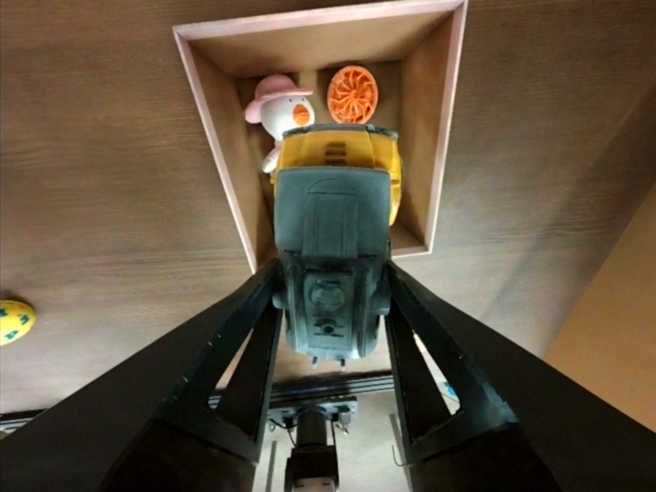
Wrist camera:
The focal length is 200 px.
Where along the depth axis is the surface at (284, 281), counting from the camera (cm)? 8.2
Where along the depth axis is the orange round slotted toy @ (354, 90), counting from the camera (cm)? 19.5
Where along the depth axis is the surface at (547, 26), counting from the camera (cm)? 21.2
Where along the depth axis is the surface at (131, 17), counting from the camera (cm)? 19.1
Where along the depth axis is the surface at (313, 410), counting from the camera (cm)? 41.6
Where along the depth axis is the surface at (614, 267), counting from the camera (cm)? 34.8
